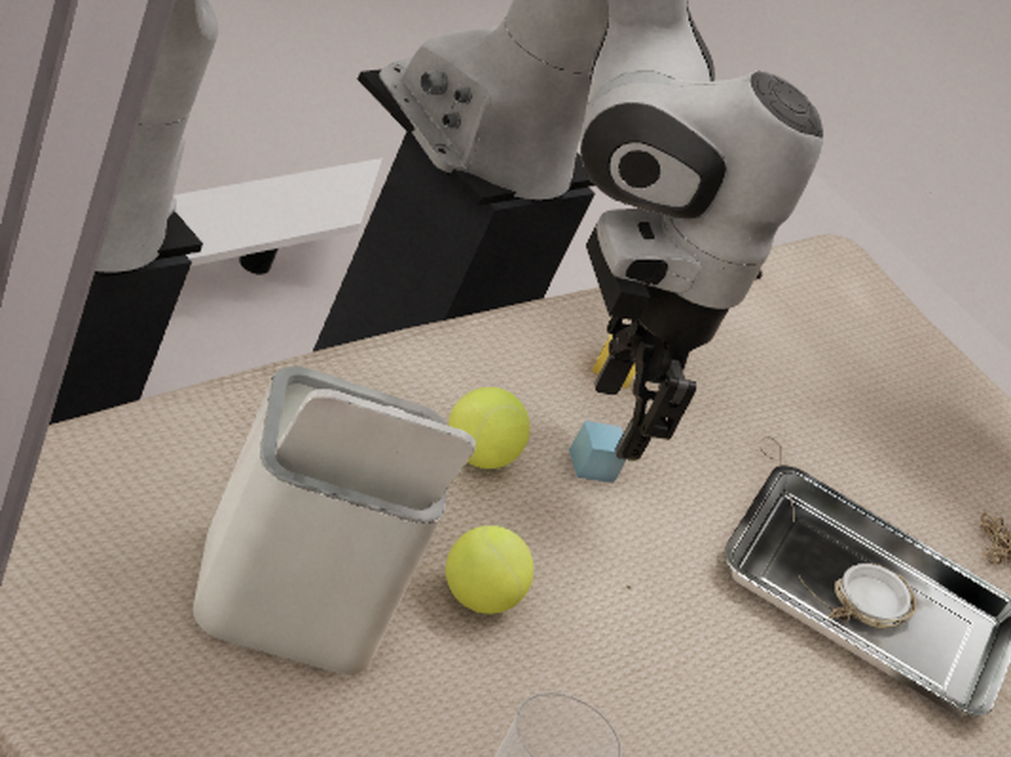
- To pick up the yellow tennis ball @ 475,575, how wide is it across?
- 0.2ft
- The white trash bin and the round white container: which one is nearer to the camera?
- The white trash bin
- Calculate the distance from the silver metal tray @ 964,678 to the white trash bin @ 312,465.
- 2.2ft
